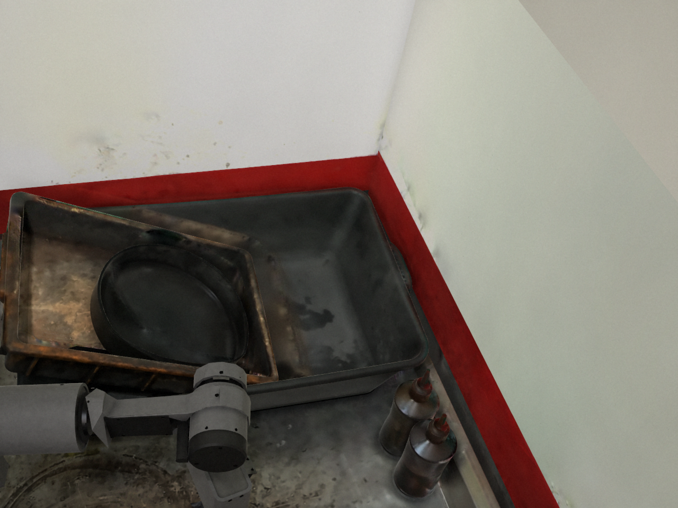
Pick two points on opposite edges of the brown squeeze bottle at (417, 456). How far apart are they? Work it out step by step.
Real span ≈ 5.9 cm
Edge pixels: (404, 450), (443, 469)
Span in pixels = √((443 - 404)² + (469 - 450)²) = 43 px
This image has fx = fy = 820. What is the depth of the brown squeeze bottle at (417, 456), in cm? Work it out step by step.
Distance from the camera = focal length × real span / span in pixels = 820 × 5.9 / 43 = 112.5 cm
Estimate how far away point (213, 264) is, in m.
1.334
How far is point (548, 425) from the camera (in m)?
0.973
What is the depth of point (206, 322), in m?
1.257
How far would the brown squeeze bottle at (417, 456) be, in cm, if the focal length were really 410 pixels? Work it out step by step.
Distance from the camera = focal length × real span / span in pixels = 410 × 5.9 / 43 = 56.3 cm
